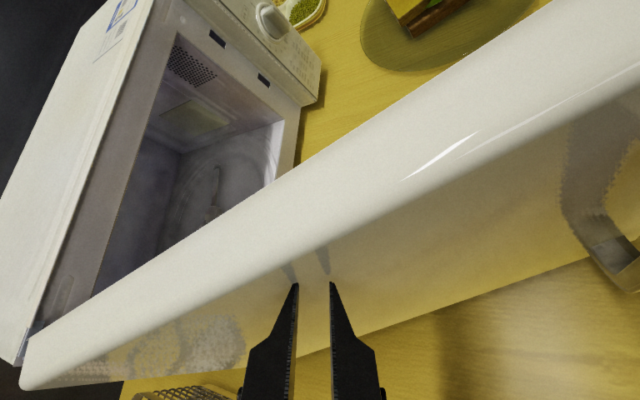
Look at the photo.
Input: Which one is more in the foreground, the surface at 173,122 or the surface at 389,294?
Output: The surface at 389,294.
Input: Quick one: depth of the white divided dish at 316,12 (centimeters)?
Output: 55.9 centimeters.
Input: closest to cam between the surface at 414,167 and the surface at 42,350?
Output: The surface at 414,167.
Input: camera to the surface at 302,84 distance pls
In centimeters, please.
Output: 44.5 centimeters.
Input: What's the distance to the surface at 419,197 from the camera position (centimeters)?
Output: 9.0 centimeters.
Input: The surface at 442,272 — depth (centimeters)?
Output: 16.9 centimeters.
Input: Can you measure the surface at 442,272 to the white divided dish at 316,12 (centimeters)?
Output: 54.6 centimeters.
